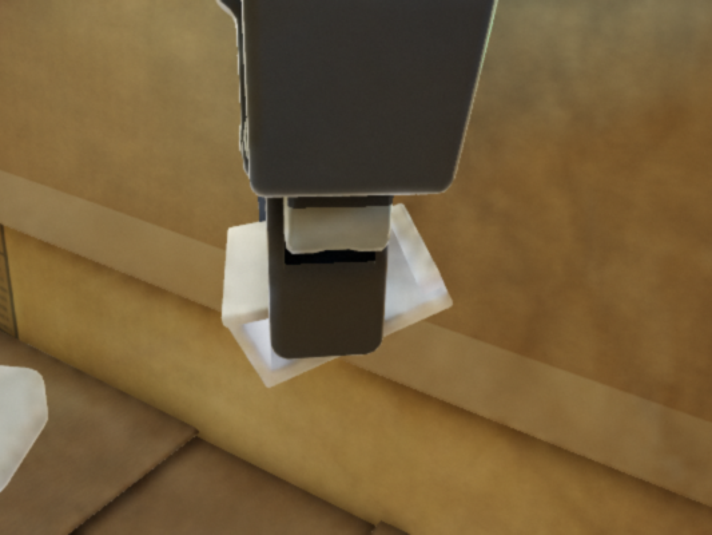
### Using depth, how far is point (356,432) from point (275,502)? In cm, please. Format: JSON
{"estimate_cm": 5.3}

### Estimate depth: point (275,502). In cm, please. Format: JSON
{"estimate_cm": 30.4}

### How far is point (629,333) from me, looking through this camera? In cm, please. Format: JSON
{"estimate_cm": 20.6}

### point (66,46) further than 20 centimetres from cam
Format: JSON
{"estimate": true}

